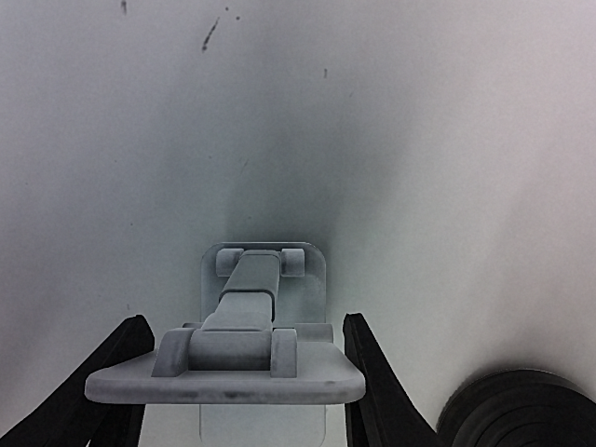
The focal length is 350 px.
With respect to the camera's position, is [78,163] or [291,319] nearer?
[291,319]

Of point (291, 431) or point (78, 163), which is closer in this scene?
point (291, 431)

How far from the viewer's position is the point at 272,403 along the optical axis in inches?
2.85

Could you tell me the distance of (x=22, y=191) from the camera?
23.4cm

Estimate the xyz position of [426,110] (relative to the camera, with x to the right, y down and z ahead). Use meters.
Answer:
(0.084, -0.074, 0.234)

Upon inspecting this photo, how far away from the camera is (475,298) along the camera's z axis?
234 millimetres

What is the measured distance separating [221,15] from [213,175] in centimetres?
10.7

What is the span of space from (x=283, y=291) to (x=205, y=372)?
0.107 meters

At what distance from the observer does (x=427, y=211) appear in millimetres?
234

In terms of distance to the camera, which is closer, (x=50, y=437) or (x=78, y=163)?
(x=50, y=437)

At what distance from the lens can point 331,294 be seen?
0.234m

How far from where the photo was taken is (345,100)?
23.4 cm

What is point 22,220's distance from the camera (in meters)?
0.234

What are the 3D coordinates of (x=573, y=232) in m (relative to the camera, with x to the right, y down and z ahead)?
(0.178, 0.006, 0.234)

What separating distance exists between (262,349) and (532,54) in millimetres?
261

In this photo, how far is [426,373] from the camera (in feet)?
0.766

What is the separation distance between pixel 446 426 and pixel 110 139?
0.287 meters
